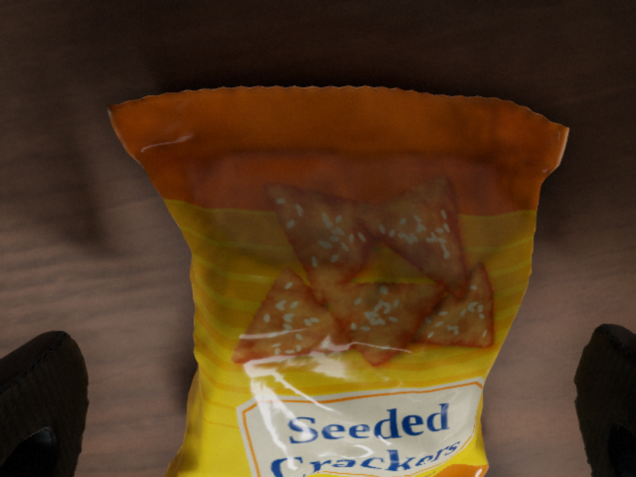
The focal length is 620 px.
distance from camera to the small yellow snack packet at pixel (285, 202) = 89 mm
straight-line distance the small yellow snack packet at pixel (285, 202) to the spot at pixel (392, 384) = 32 mm
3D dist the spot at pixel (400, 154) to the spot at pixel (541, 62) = 29 mm
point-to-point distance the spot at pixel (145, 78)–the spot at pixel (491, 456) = 105 mm
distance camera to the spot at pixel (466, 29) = 99 mm
